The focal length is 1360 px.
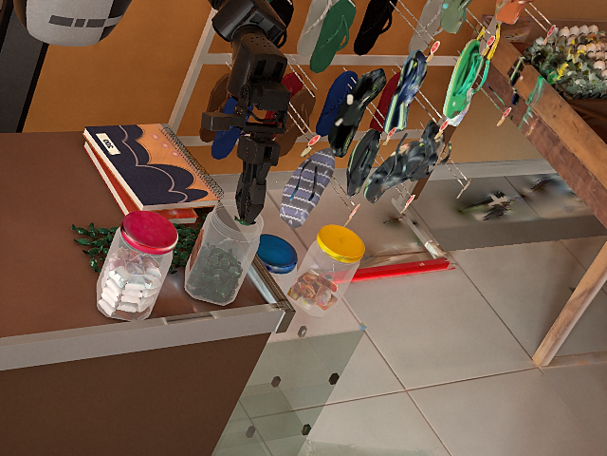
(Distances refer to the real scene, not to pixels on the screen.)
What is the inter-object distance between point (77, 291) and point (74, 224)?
0.676 ft

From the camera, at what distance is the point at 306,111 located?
4.068 metres

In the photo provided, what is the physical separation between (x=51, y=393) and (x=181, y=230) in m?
0.486

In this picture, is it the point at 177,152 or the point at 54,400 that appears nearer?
the point at 54,400

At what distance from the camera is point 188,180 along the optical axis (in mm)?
3080

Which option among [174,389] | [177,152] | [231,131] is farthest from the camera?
[231,131]

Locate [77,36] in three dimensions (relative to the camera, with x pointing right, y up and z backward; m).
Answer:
(-0.513, 0.433, -3.084)

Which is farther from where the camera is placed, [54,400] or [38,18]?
[38,18]

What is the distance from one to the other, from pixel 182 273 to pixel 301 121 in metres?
1.313

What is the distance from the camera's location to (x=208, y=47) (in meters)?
3.911

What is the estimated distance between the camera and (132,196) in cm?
298.5

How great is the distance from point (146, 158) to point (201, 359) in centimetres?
50.1

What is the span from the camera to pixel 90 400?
2.791 m

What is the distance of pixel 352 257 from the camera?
3218mm

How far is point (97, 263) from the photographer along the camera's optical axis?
280.2 centimetres

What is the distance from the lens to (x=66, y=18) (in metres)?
3.028

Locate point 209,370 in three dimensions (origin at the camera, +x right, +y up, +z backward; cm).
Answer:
(-20.3, -30.5, -292.7)
